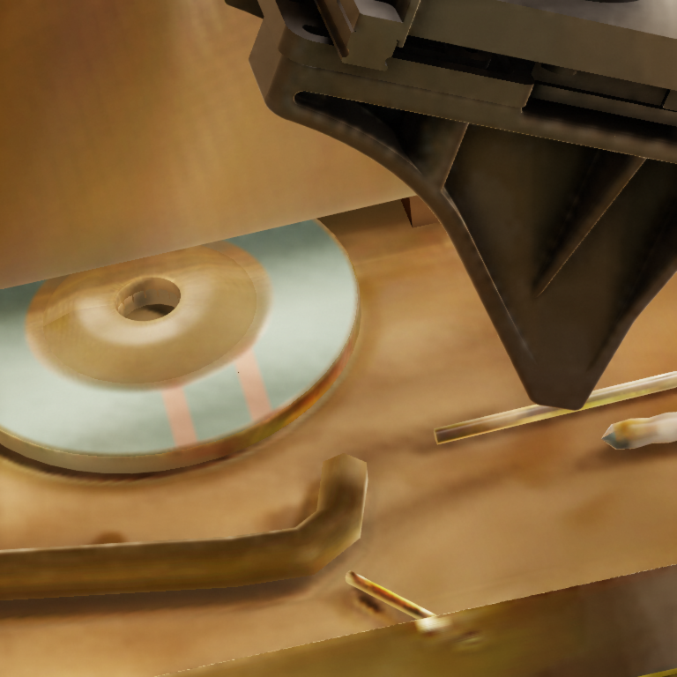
* **the spot at (290, 159) / the thin metal pin at pixel (413, 607) distance:** 12.7 centimeters
* **est. distance the spot at (546, 290) to the spot at (644, 421):** 4.4 centimeters
* **the thin metal pin at pixel (413, 607) depth (from camera):** 53.1 centimeters
